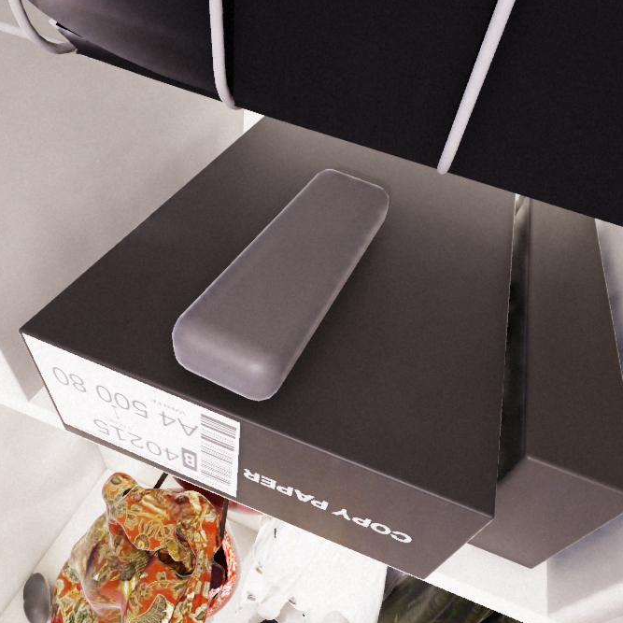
Of the point at (58, 372) and the point at (21, 522), the one with the larger depth is the point at (21, 522).
Looking through the camera, the grey case at (298, 257) is about 23 cm away.
Of the pair the point at (13, 219) and the point at (427, 41), the one farther out is the point at (13, 219).
By my estimate, the point at (556, 189) is 9 cm from the camera.
In this photo, of the point at (503, 431) and the point at (318, 31), the one closer to the camera is the point at (318, 31).
